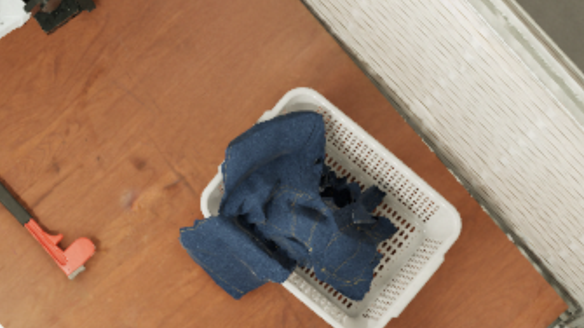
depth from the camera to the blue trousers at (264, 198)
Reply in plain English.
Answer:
14.5 feet.
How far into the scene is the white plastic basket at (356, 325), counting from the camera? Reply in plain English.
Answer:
About 14.6 feet.
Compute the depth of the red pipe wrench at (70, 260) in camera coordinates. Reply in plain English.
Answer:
The red pipe wrench at (70, 260) sits about 14.7 feet away.
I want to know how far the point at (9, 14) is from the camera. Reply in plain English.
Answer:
I'd say 13.6 feet.
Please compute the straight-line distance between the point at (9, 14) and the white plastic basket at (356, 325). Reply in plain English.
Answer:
I get 2.5 feet.
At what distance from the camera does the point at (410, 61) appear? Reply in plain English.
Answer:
Roughly 14.2 feet from the viewpoint.
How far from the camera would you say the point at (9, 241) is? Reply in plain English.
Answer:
Its depth is about 14.7 feet.
